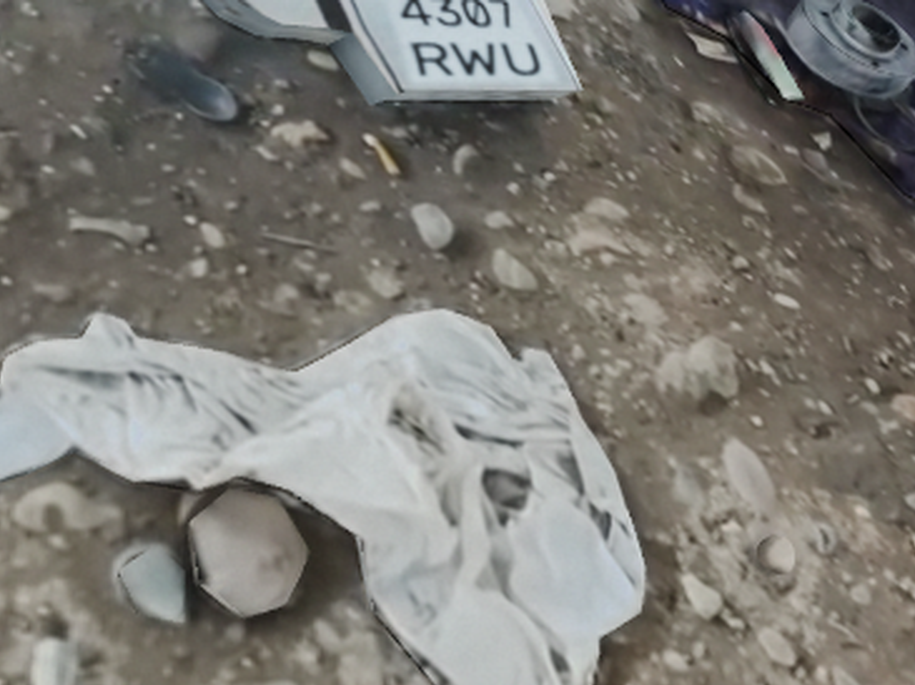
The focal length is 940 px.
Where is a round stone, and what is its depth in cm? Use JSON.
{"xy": [221, 540], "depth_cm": 42.7}
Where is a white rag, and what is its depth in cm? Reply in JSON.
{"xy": [475, 555], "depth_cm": 46.9}
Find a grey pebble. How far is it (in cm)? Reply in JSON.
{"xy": [154, 568], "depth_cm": 42.1}
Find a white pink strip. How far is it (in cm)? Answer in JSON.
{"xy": [790, 89], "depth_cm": 84.1}
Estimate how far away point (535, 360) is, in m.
0.572
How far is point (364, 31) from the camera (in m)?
0.667
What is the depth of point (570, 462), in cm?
51.8
